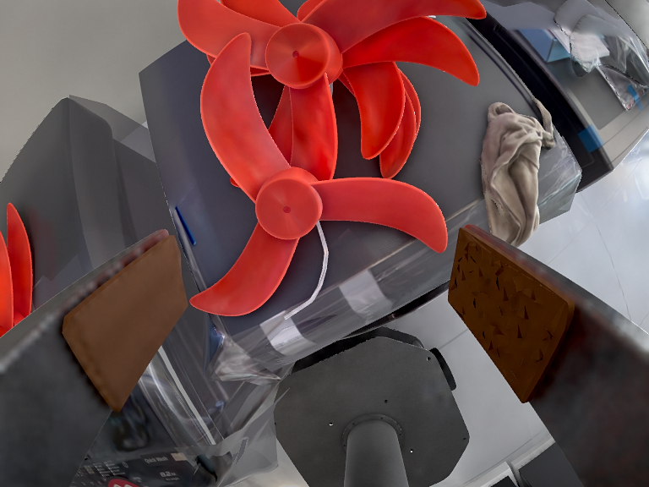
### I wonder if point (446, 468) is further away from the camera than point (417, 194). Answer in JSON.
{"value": true}

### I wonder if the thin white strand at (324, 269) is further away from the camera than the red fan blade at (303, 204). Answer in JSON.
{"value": true}

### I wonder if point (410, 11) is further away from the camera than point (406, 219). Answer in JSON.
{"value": false}

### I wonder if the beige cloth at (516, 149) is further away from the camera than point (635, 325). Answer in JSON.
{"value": true}

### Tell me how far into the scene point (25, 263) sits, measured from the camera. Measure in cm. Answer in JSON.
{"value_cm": 25.2}

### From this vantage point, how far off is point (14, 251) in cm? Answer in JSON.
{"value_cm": 24.5}

